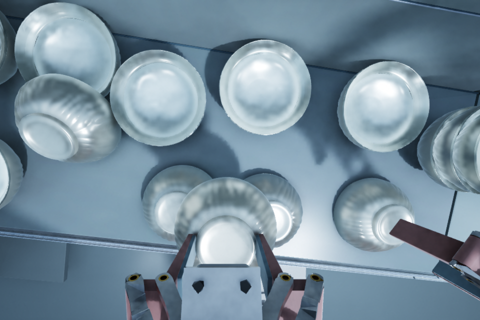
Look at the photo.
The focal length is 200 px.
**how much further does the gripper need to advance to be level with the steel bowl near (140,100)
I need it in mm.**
92 millimeters.

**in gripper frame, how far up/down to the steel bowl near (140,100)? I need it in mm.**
Up by 152 millimeters.

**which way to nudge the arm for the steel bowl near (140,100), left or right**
Left.

